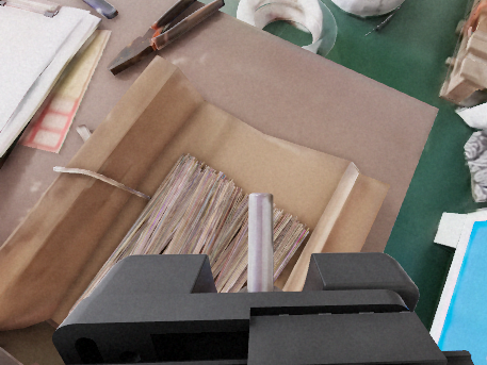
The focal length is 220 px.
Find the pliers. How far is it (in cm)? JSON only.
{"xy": [140, 48], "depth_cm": 30.7}
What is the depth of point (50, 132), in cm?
27.9
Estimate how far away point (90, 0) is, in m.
0.34
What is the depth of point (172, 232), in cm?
24.2
